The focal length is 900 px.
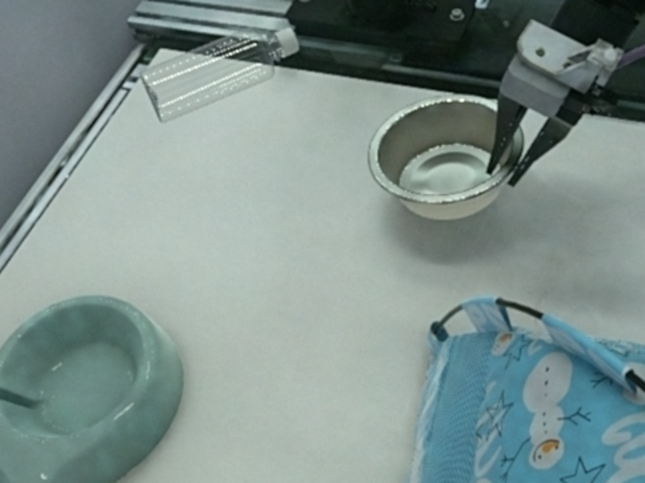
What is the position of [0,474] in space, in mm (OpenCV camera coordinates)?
(-243, 176, 678)

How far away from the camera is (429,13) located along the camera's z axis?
943 millimetres

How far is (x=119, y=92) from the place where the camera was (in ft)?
3.359

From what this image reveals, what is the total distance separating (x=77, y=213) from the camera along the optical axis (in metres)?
0.892

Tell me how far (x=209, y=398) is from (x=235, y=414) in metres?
0.028

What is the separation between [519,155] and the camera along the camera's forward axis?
2.417ft

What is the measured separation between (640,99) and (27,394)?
62.4cm

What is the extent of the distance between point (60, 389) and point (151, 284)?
0.125 meters

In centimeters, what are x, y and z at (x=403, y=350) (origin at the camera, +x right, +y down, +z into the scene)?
(6.6, 8.9, 73.5)

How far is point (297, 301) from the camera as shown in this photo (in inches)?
30.81

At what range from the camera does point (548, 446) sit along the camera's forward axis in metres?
0.436

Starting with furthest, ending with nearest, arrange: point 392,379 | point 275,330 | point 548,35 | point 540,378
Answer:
point 275,330, point 392,379, point 548,35, point 540,378

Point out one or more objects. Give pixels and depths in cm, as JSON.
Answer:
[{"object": "clear plastic bottle", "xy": [253, 61], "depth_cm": 92.1}]

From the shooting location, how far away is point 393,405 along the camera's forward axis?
707 mm

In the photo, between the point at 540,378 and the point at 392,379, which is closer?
the point at 540,378

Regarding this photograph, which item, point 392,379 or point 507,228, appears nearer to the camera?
point 392,379

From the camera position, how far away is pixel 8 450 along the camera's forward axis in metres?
0.683

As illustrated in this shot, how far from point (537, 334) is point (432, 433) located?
0.128 m
